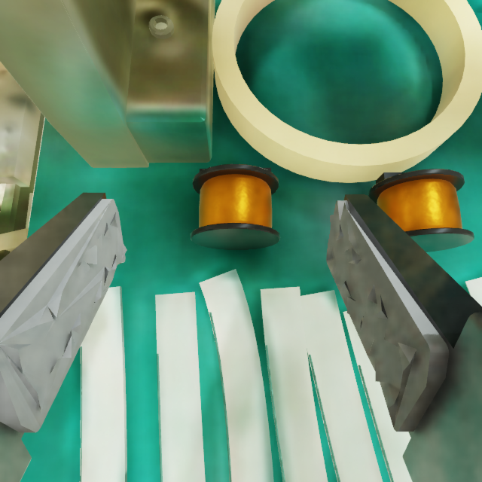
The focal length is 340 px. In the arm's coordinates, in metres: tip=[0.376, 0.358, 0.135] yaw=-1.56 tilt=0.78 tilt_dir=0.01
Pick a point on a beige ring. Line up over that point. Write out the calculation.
Beige ring: at (465, 68)
Spot straight below the gripper: (230, 268)
Error right in the picture ≈ 0.085 m
Error up in the picture ≈ 0.072 m
Picture right, in the arm's axes = (cos(yaw), sin(yaw)) = (cos(-1.56), sin(-1.56)) = (0.011, -1.000)
Picture up, in the arm's axes = (-sin(yaw), cos(yaw)) = (1.000, 0.011)
Move = error right × picture right + error up × picture up = 0.085 × (0.011, -1.000) + 0.072 × (1.000, 0.011) = (0.073, -0.084) m
Goal = tip + move = (0.376, 0.358) + (0.073, -0.084) = (0.449, 0.274) m
Length of the move = √(0.073² + (-0.084)²) = 0.111 m
Lined up before the move (within 0.02 m)? 0.111 ≥ 0.02, so no
